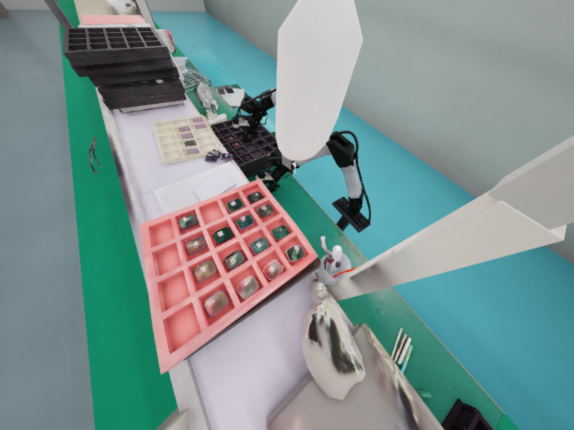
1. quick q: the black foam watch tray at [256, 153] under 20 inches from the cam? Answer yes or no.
no
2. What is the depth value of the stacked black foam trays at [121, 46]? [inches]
28.0
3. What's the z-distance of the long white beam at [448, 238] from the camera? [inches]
6.9
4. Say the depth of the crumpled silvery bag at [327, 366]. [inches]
12.5
